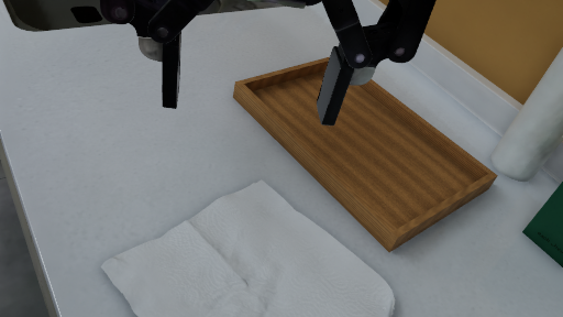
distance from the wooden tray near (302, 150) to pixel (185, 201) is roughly 15 cm
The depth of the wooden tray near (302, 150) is 57 cm.
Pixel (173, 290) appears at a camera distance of 42 cm.
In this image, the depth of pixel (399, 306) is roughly 46 cm.
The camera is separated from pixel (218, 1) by 90 cm.
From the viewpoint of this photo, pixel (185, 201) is 50 cm away.
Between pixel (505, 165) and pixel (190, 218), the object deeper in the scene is pixel (505, 165).
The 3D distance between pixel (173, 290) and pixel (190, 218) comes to 8 cm.
